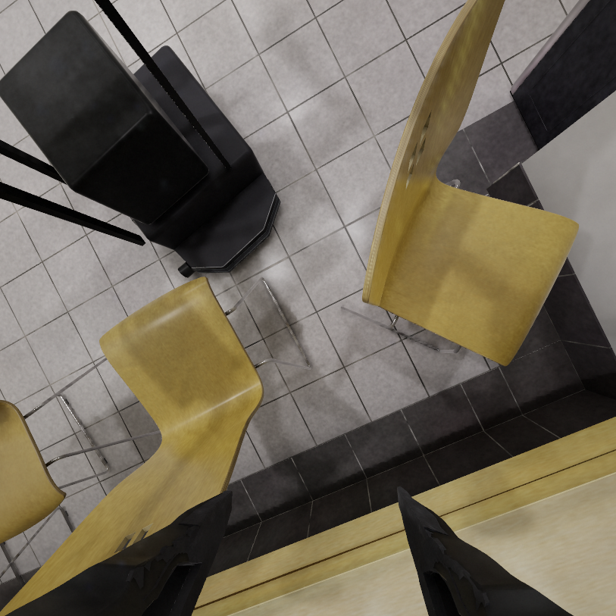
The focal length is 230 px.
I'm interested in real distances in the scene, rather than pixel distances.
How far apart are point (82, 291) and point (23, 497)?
90.3 cm

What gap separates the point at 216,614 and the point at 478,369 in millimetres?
1152

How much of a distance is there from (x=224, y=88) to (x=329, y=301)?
113.5 cm

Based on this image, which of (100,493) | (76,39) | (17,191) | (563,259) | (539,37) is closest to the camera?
(563,259)

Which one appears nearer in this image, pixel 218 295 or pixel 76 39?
pixel 76 39

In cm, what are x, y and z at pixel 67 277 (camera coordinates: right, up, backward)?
(-125.1, 14.8, -130.4)

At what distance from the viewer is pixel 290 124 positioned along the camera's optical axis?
1.106 metres

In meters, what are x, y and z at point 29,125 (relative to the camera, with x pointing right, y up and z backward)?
(-0.778, 0.513, -0.727)

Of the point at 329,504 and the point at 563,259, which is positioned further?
the point at 329,504

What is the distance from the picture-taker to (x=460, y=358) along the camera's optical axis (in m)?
0.986

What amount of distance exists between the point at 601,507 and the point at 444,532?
491 millimetres

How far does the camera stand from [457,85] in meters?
0.317

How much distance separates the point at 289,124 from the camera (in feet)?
3.630

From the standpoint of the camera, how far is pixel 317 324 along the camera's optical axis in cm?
109.2

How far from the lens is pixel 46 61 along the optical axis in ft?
2.372

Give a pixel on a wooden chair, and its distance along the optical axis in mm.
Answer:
(481, 263), 569 mm

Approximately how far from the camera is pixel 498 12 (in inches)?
11.38

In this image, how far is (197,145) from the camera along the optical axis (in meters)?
0.960
